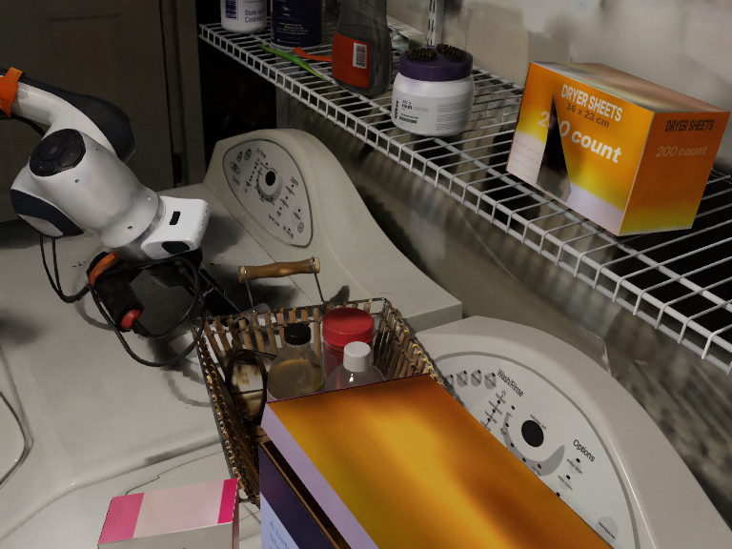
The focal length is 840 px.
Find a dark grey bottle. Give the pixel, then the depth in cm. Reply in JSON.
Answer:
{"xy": [367, 28], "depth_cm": 112.3}

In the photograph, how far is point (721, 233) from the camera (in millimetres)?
1057

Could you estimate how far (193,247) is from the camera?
1000 millimetres

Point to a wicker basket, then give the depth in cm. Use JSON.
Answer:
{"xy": [245, 446], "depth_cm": 94.9}

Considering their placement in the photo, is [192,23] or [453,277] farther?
[192,23]

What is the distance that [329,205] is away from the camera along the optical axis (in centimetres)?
131.7

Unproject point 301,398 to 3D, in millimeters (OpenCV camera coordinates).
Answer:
(-47, 91, 620)

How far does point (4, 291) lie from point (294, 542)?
0.854m

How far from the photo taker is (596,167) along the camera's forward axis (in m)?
0.811

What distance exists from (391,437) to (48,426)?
59.3cm

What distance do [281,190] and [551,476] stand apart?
0.706 m

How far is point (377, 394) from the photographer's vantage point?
649 millimetres

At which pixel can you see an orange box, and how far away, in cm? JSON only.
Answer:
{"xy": [618, 122], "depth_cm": 78.1}

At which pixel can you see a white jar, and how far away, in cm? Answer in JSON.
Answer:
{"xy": [446, 99], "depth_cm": 101.7}

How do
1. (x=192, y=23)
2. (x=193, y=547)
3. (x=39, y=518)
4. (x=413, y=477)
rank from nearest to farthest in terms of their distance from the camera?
(x=413, y=477) < (x=193, y=547) < (x=39, y=518) < (x=192, y=23)

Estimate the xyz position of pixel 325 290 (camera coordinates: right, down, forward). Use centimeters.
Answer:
(-6.1, 2.4, 126.1)

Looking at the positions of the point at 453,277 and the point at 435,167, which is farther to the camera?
the point at 453,277

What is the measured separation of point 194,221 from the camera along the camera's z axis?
1002 millimetres

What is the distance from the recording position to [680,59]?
1.043m

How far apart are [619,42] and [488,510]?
770 mm

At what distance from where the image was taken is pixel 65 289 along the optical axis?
1.287 metres
